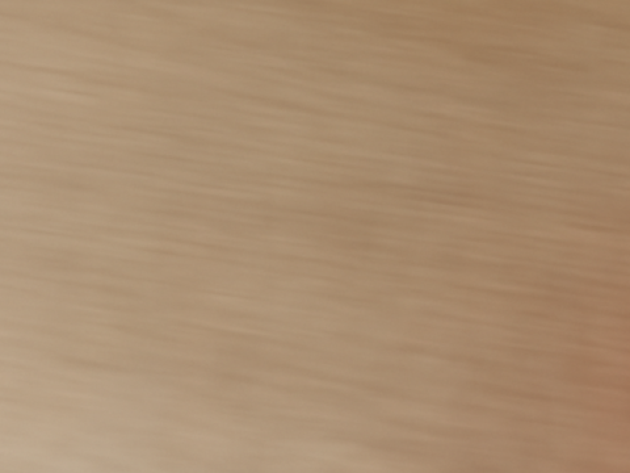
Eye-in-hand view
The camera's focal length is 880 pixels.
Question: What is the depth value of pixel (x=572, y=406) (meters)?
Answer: Approx. 0.244 meters.

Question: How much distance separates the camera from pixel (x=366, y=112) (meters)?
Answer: Approx. 0.249 meters.

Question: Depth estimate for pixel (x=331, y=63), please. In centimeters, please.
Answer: Approx. 24.9 centimeters.

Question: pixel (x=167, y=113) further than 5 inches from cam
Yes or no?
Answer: Yes.

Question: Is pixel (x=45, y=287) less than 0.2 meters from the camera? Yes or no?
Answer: No.

